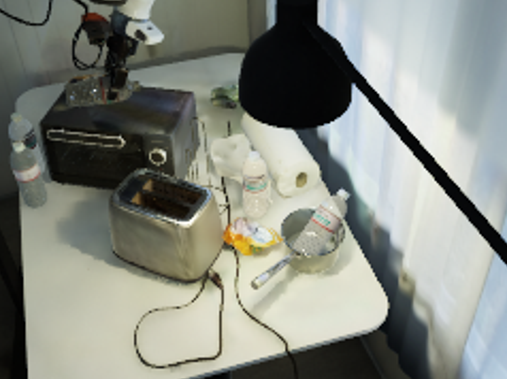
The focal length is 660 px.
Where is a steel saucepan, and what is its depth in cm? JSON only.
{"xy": [307, 262], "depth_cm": 151.5}
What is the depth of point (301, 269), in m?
1.54
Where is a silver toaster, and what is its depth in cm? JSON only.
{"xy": [158, 226], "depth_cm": 145.3}
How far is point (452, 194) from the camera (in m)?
0.75
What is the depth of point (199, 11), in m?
2.62
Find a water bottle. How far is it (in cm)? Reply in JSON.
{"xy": [326, 211], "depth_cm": 152.0}
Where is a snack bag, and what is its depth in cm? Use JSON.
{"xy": [248, 239], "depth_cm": 157.7}
